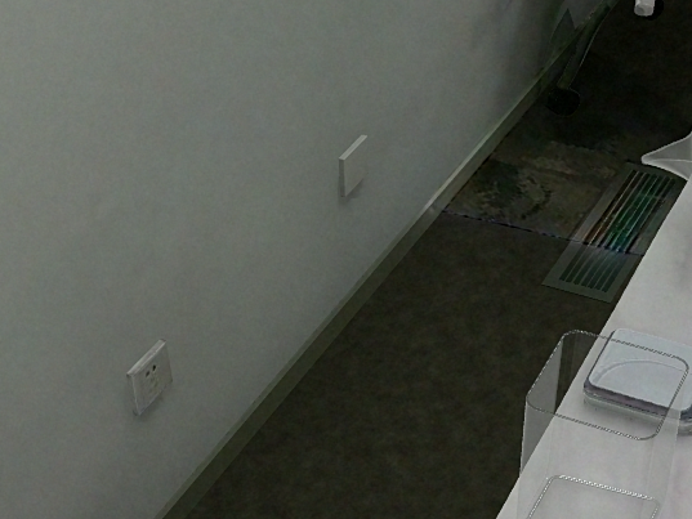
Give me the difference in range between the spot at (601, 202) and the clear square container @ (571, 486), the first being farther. 1.81 meters.
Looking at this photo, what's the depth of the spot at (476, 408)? 2.52 meters.
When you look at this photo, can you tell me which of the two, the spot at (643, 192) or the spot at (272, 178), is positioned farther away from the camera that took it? The spot at (643, 192).
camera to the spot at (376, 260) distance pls 2.80 meters.
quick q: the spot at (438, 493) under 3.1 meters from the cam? Yes.
